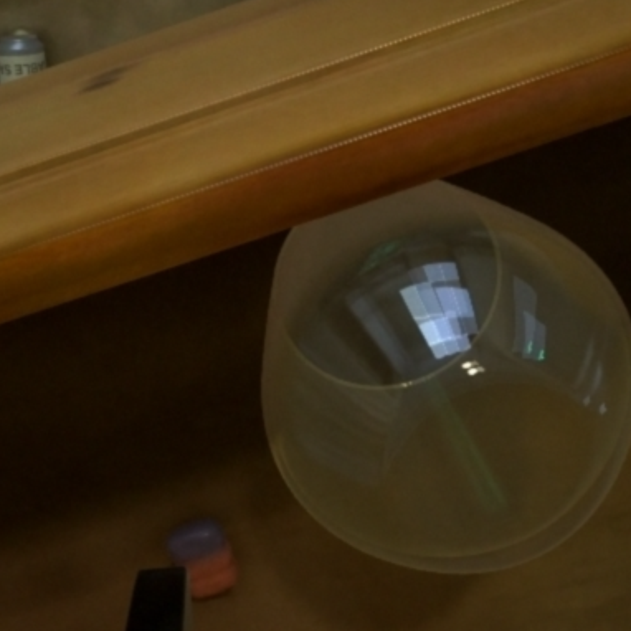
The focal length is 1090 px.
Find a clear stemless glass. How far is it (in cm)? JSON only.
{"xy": [390, 410], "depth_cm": 22.1}
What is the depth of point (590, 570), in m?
0.379
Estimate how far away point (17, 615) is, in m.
0.365
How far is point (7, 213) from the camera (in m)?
0.183
